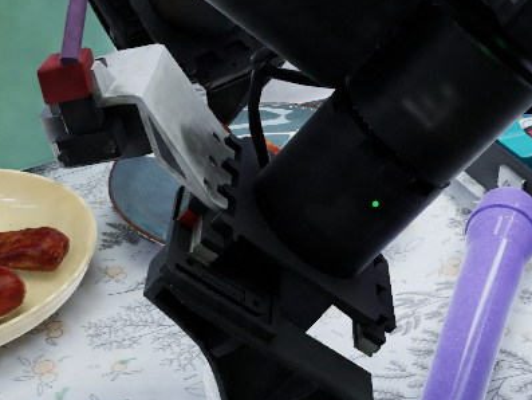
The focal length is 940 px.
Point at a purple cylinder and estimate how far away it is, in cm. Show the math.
Pixel: (488, 300)
Edges: (442, 328), (499, 348)
Apparent size = √((499 − 442)² + (348 − 328)²) = 60 px
Real size ≈ 3.3 cm
Distance = focal length × real size ÷ apparent size = 940 × 3.3 ÷ 60 = 51.7 cm
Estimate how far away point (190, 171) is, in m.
0.341
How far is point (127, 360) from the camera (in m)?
0.543
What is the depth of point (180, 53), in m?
0.530
